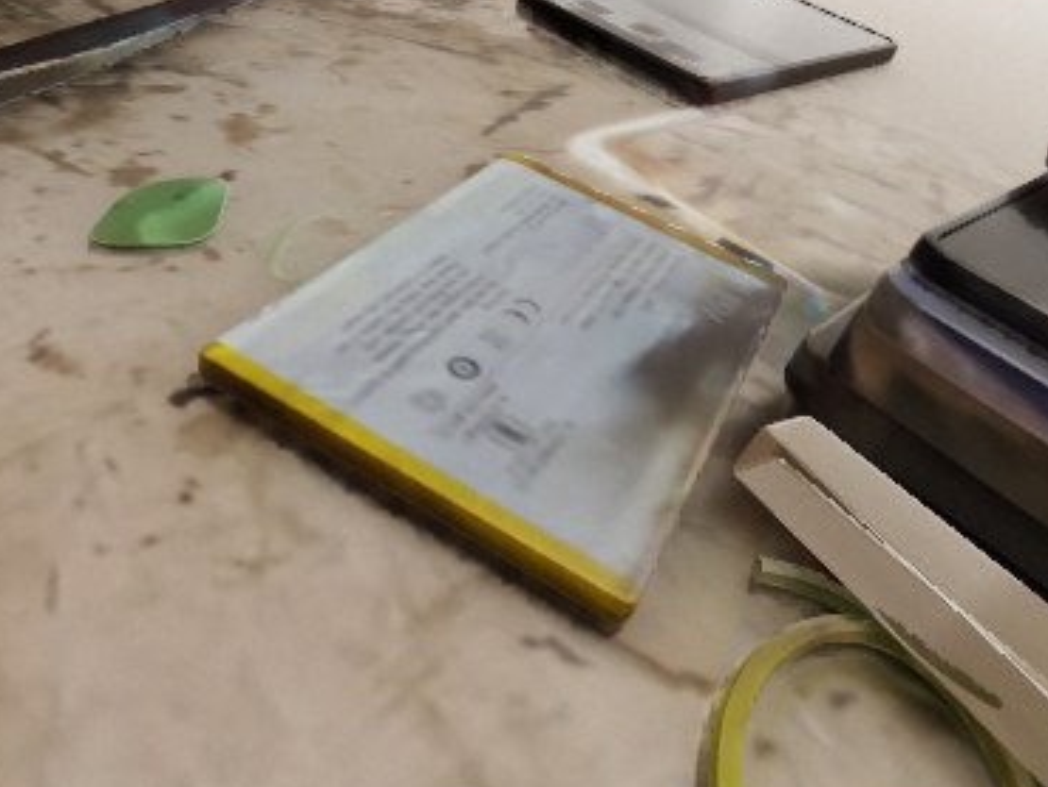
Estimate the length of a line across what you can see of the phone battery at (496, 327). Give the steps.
Real span ≈ 6.2 cm
Endpoints: (359, 246), (707, 452)
Apparent span = √((707 - 359)² + (452 - 246)²) = 404 px
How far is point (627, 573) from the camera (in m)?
0.095
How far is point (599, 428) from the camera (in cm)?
11.3
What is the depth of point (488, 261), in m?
0.140
